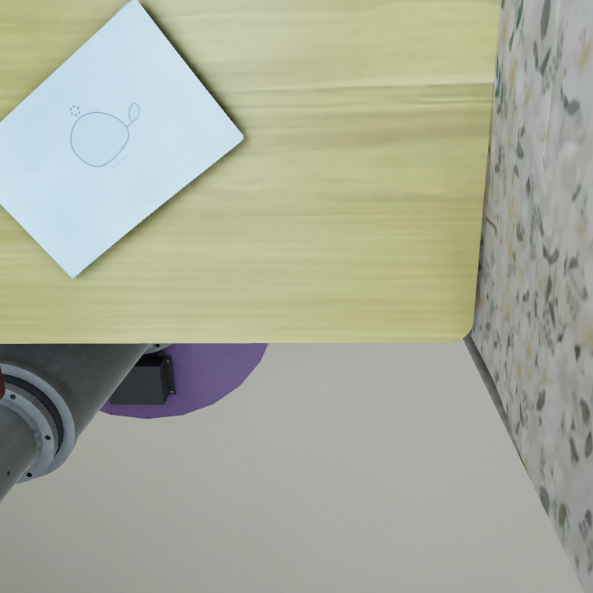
**Question:** depth from camera for the light blue photo album at (73, 175)
**Answer:** 20.5 inches

**Question:** Is pixel (85, 371) in excess of 10 inches from the lens?
**Answer:** yep

**Question:** I'd like to know which is nearer the camera: pixel (186, 378) or pixel (69, 366).
**Answer:** pixel (69, 366)

